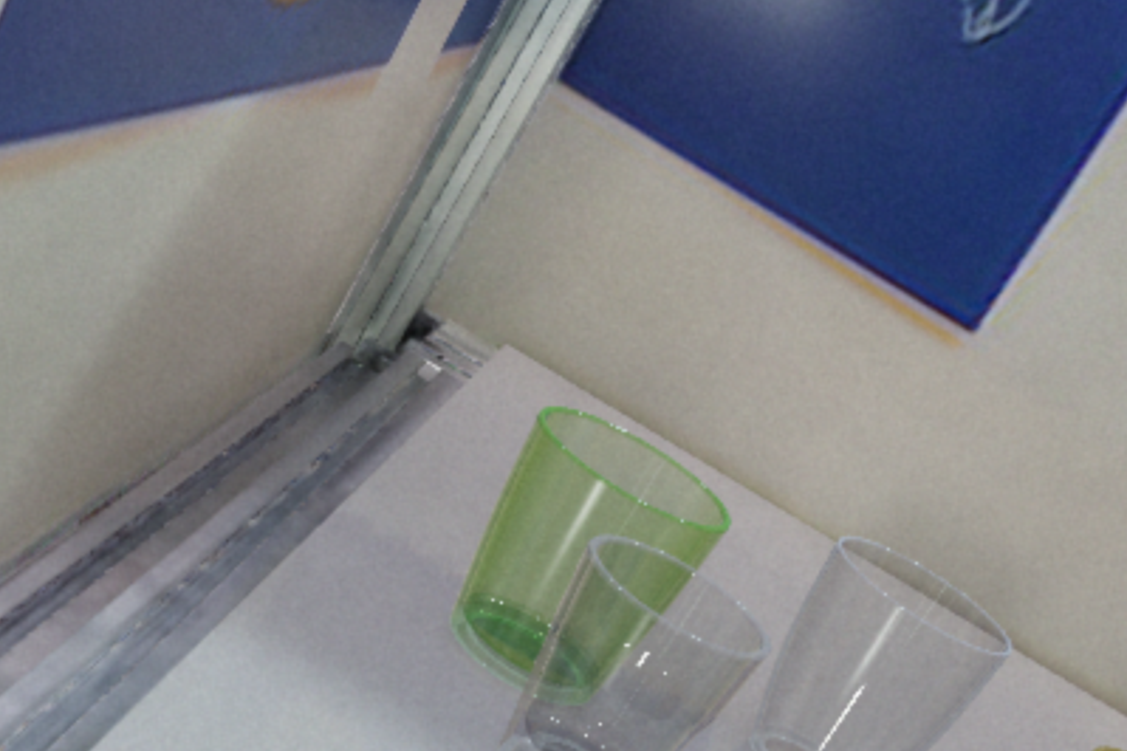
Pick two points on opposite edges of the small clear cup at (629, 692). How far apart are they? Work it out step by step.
Physical span ≈ 5.3 cm
Opposite edges: (547, 638), (695, 736)
Span in the image = √((695 − 547)² + (736 − 638)²) = 178 px
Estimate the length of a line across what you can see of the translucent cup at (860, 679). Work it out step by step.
Physical span ≈ 6.6 cm
Opposite edges: (788, 631), (943, 734)
Span in the image = √((943 − 788)² + (734 − 631)²) = 186 px
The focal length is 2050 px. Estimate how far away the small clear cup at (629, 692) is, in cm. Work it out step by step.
Distance = focal length × physical span ÷ span in the image = 2050 × 5.3 ÷ 178 = 61.0 cm
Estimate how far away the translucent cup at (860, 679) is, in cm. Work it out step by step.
Distance = focal length × physical span ÷ span in the image = 2050 × 6.6 ÷ 186 = 72.7 cm
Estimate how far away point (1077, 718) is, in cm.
103.9
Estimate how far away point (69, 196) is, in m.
0.507
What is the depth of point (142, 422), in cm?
73.9
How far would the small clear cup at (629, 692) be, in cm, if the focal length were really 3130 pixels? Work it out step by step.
Distance = focal length × physical span ÷ span in the image = 3130 × 5.3 ÷ 178 = 93.2 cm
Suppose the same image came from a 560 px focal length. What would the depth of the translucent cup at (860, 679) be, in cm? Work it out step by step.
Distance = focal length × physical span ÷ span in the image = 560 × 6.6 ÷ 186 = 19.9 cm
